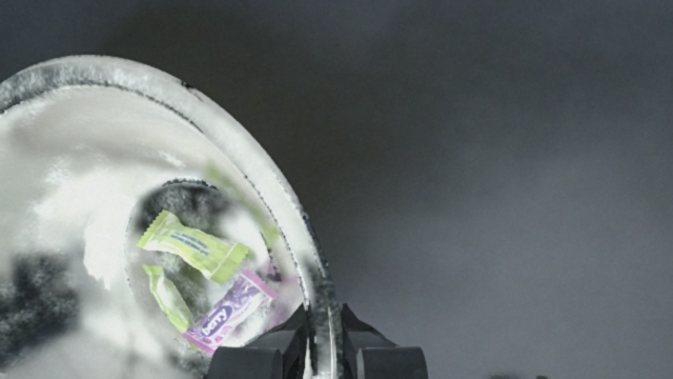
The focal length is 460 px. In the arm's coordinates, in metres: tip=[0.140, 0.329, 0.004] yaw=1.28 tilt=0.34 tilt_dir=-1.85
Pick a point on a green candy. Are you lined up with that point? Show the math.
Green candy: at (205, 252)
Where the gripper would land: (376, 257)
Error right in the image ≈ -0.088 m
Error up in the image ≈ 0.015 m
Image right, in the arm's axes = (cos(yaw), sin(yaw)) = (cos(1.28), sin(1.28)) = (0.287, 0.958)
Image up, in the arm's axes = (-sin(yaw), cos(yaw)) = (-0.958, 0.287)
Move = error right * image right + error up * image up = -0.088 * (0.287, 0.958) + 0.015 * (-0.958, 0.287) = (-0.040, -0.080) m
Target = tip + move = (0.140, 0.329) + (-0.040, -0.080) = (0.100, 0.249) m
Length of the move = sqrt((-0.040)^2 + (-0.080)^2) = 0.089 m
Lined up (within 0.02 m)? 0.089 >= 0.02, so no
